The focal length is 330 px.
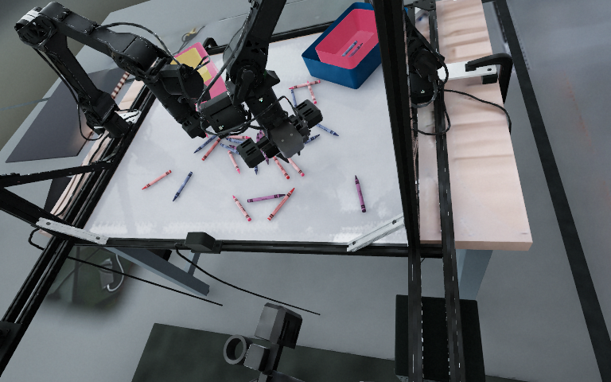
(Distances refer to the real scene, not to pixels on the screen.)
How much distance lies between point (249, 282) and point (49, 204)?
1.580 metres

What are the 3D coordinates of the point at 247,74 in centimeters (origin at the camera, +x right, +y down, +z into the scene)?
(-9.4, -18.7, 52.6)

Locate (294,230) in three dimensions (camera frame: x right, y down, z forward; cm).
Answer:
(-2.2, 8.2, 68.3)

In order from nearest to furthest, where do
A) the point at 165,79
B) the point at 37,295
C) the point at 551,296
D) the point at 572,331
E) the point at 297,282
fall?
the point at 165,79 < the point at 37,295 < the point at 572,331 < the point at 551,296 < the point at 297,282

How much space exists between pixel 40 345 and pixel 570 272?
2.415 metres

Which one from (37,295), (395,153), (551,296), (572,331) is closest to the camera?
(395,153)

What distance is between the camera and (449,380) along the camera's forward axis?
46.1 cm

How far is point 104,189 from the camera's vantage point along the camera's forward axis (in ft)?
3.145

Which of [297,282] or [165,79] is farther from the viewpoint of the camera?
[297,282]

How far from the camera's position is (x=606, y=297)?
1.082 m

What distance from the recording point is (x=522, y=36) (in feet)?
5.982

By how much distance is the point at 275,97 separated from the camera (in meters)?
0.611

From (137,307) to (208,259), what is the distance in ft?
1.373

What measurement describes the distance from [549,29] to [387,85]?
210.2 cm

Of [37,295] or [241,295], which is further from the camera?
[241,295]

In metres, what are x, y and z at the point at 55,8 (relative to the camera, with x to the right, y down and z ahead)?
(-0.512, -0.374, 0.673)

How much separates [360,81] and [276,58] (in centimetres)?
34.6

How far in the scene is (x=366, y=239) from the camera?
57.3cm

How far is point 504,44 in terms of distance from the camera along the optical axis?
1.828 meters

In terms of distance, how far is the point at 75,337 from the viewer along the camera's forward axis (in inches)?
65.13

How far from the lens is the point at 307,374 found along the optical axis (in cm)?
122.5

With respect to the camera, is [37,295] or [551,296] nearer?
[37,295]

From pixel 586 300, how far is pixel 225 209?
1.209 meters
